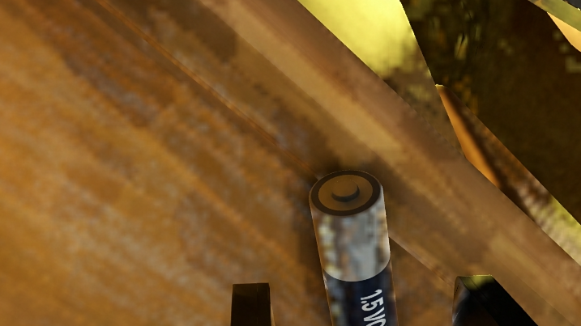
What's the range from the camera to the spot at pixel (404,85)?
approximately 26.7 cm

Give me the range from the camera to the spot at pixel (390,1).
approximately 33.6 cm

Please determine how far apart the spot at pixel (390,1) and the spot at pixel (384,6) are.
approximately 1.7 cm

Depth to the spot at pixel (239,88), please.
approximately 16.0 cm

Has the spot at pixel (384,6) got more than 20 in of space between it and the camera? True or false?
false

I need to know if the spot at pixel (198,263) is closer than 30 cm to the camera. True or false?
true

